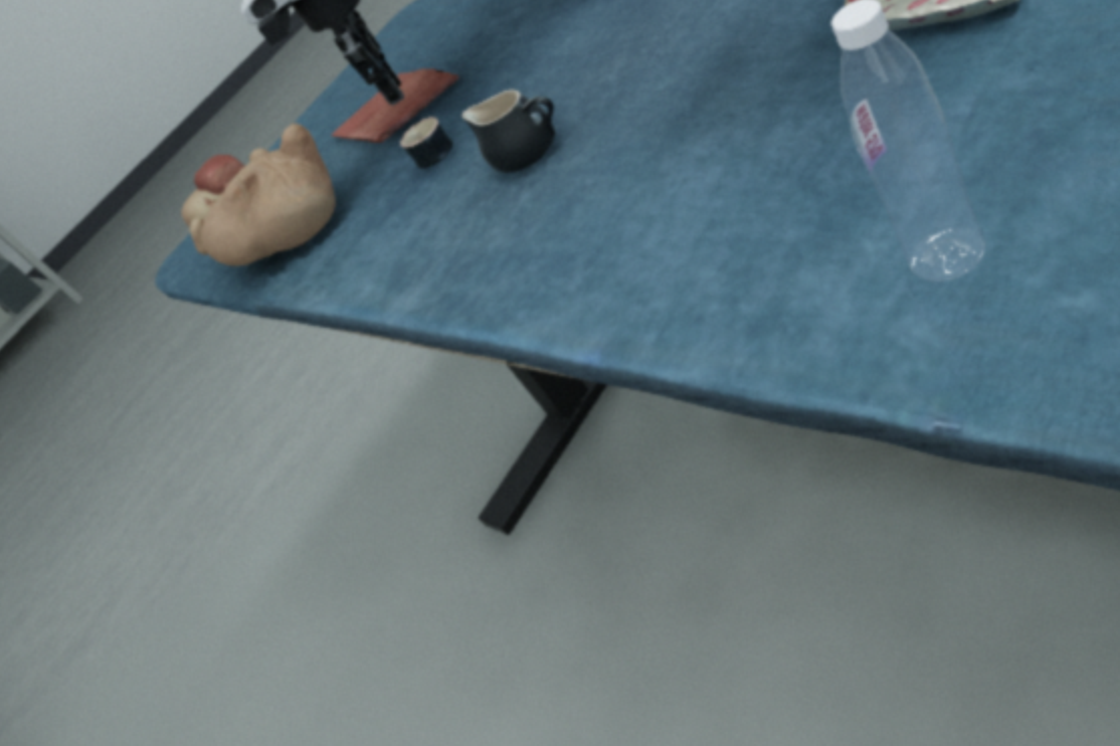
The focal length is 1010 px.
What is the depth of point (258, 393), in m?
2.670
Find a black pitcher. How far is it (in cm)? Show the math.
Position in the image: (507, 147)
Endpoints: (478, 148), (552, 111)
Span in the image = sqrt((552 - 478)**2 + (148 - 111)**2) = 83 px
Actual span ~ 9.9 cm
Distance from the camera = focal length * actual span / span in the image = 1010 * 9.9 / 83 = 120.5 cm
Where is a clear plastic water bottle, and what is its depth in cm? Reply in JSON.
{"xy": [934, 216], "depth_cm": 69.0}
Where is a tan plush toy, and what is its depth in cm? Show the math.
Position in the image: (222, 200)
Endpoints: (189, 228), (327, 171)
Span in the image = sqrt((327 - 189)**2 + (228 - 171)**2) = 149 px
Actual span ~ 20.3 cm
Distance from the camera = focal length * actual span / span in the image = 1010 * 20.3 / 149 = 137.6 cm
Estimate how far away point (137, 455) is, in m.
2.768
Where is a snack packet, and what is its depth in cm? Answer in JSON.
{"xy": [927, 3], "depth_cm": 93.9}
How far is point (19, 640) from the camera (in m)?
2.425
